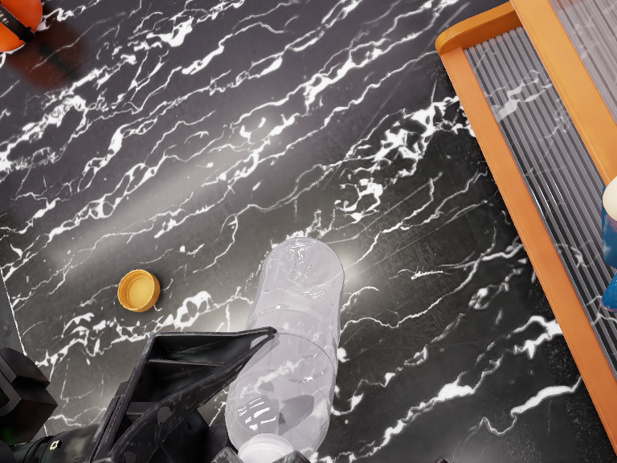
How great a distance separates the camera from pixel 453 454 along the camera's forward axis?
1.673ft

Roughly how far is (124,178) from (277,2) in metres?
0.252

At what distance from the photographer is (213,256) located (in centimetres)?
63.0

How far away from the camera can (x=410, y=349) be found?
1.790 ft

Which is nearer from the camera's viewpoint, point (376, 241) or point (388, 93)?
point (376, 241)

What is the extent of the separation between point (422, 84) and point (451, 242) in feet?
0.527

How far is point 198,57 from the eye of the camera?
714 mm

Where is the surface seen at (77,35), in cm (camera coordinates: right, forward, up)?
(-27.8, 78.1, 23.6)

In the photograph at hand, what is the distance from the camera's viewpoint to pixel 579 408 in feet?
1.619

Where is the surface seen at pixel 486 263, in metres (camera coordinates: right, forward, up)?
(0.151, 0.549, -0.027)

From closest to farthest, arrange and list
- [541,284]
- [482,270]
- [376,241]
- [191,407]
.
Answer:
[191,407]
[541,284]
[482,270]
[376,241]

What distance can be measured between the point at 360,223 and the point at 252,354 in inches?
9.57

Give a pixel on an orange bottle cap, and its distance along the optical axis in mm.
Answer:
[142,296], 638 mm

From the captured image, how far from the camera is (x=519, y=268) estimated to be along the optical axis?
0.540 m

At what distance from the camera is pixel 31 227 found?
710 millimetres

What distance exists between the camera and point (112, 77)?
0.743 m

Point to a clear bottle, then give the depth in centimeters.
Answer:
[296, 272], 44.6 centimeters

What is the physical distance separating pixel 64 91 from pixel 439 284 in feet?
1.618

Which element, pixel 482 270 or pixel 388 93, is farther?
pixel 388 93
